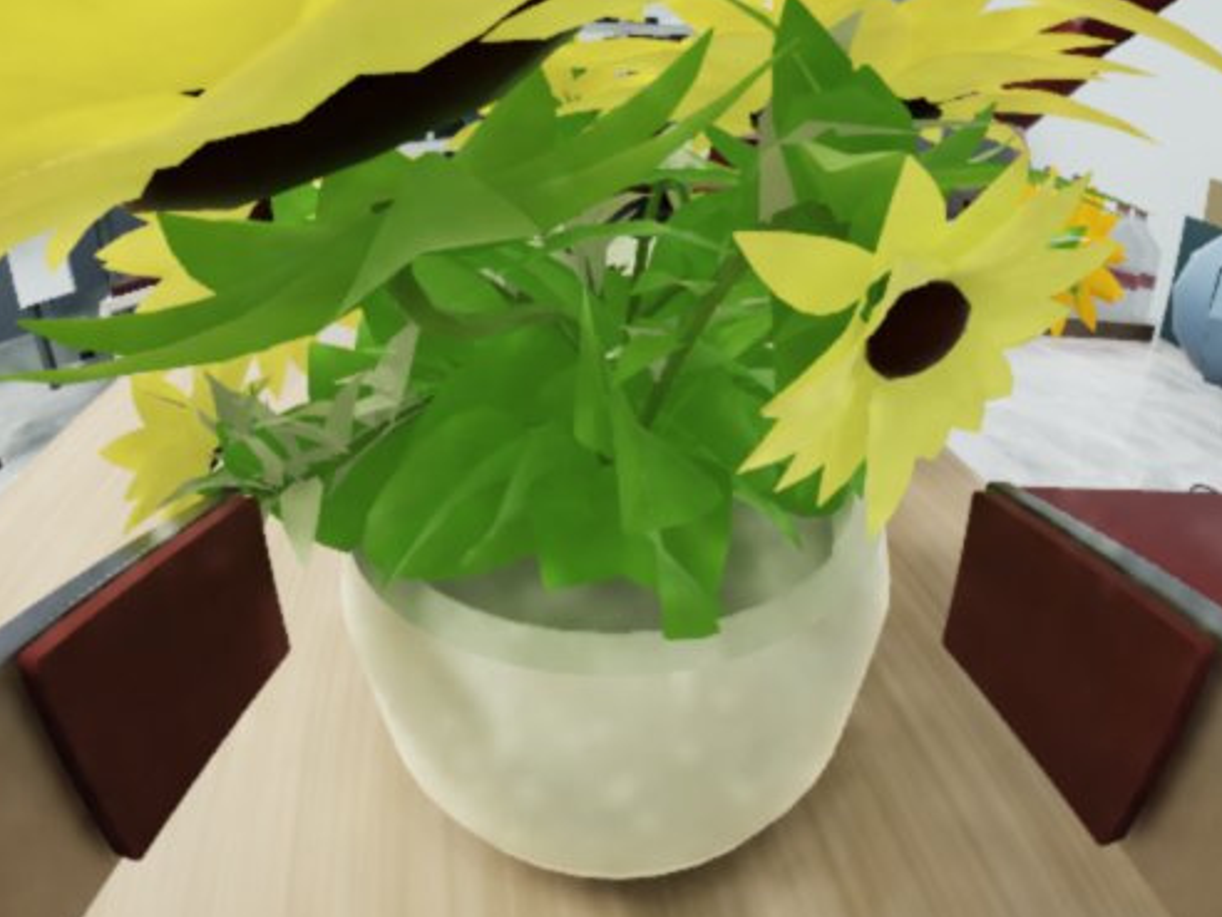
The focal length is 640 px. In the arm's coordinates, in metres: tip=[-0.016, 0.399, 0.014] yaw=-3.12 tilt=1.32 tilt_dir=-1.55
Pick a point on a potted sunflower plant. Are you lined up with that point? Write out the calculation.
Potted sunflower plant: at (686, 567)
Going straight down, the gripper lands at: (619, 643)
Gap right in the picture ≈ 0.010 m
Gap up in the picture ≈ 0.013 m
Picture right, in the arm's axes = (cos(yaw), sin(yaw)) = (cos(-3.12), sin(-3.12)) = (-1.000, -0.022)
Picture up, in the arm's axes = (-sin(yaw), cos(yaw)) = (0.022, -1.000)
Move = gap right × picture right + gap up × picture up = 0.010 × (-1.000, -0.022) + 0.013 × (0.022, -1.000) = (-0.010, -0.013) m
Target = tip + move = (-0.016, 0.399) + (-0.010, -0.013) = (-0.026, 0.386) m
Length of the move = √((-0.010)² + (-0.013)²) = 0.016 m
Lined up (within 0.02 m)? 0.016 < 0.02, so yes
